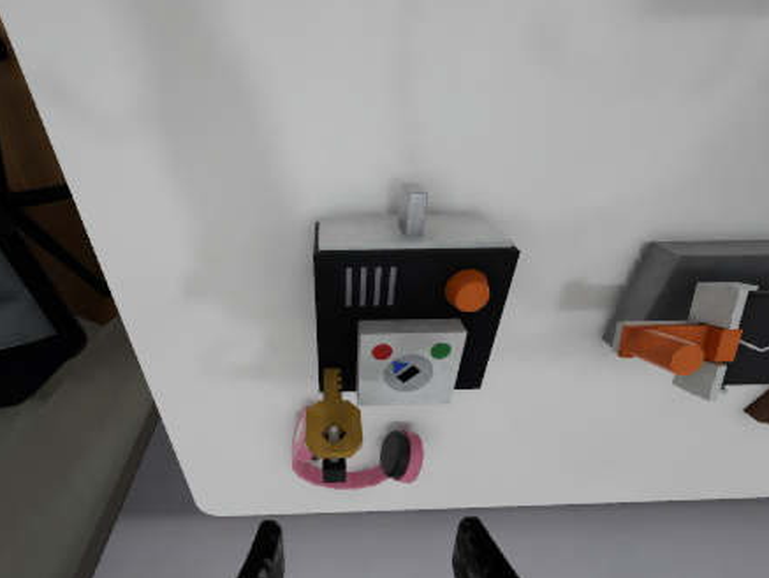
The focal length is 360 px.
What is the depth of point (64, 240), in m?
0.99
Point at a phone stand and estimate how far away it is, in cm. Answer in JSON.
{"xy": [671, 284], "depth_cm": 23.5}
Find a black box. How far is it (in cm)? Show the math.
Position in the image: (382, 330)
Endpoints: (415, 183), (420, 404)
Size in the image = √((420 − 415)² + (404 − 183)²) = 221 px
Actual size ≈ 13.3 cm
Distance from the camera = focal length × actual size ÷ size in the image = 360 × 13.3 ÷ 221 = 21.7 cm
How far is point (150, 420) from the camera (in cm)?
59.2
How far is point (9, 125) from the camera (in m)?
0.84
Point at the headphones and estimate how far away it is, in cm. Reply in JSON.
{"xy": [398, 443], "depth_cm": 31.8}
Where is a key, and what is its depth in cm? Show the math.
Position in the image: (352, 436)
Endpoints: (306, 413), (360, 413)
Size in the image = 360 − 306 = 54 px
Actual size ≈ 2.8 cm
Distance from the camera = focal length × actual size ÷ size in the image = 360 × 2.8 ÷ 54 = 18.7 cm
